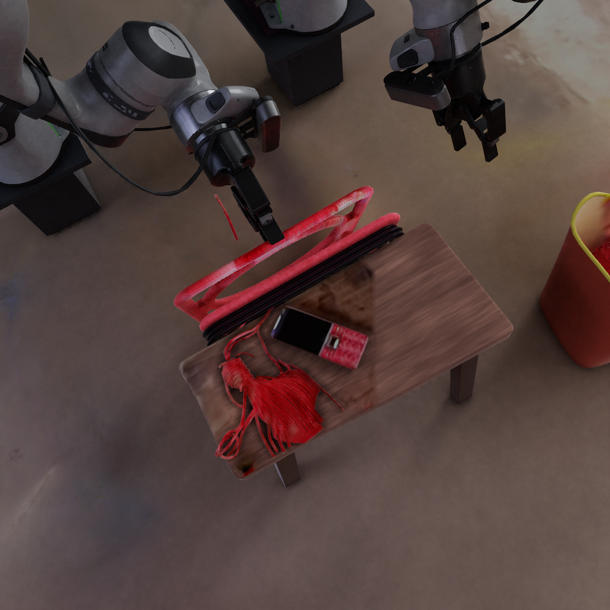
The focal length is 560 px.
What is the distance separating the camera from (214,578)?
36.74 inches

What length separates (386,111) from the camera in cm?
127.1

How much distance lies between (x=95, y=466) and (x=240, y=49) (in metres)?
1.018

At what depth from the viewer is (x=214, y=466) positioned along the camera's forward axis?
100.3 cm

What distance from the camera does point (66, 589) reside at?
95.1 cm

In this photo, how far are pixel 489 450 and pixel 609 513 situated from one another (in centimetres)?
20.6

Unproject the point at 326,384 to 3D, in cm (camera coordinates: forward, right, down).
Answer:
(72.6, 2.8, 10.3)

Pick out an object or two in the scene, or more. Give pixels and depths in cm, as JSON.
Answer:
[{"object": "mobile phone", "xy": [319, 335], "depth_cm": 73.1}, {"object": "wooden stool", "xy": [428, 291], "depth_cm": 76.3}, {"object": "red string tassels", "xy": [271, 399], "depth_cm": 71.0}]

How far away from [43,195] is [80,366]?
35.0 cm

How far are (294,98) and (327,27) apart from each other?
20.6 centimetres

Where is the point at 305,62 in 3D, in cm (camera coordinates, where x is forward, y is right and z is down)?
(119.3, 0.1, -51.5)

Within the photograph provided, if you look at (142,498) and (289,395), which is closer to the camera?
(289,395)

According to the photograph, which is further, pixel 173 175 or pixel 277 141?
pixel 173 175

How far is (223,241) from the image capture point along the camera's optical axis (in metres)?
1.179

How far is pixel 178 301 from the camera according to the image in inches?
30.46

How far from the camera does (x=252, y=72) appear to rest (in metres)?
1.352

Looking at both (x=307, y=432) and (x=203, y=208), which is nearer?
(x=307, y=432)

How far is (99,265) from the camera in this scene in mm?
1187
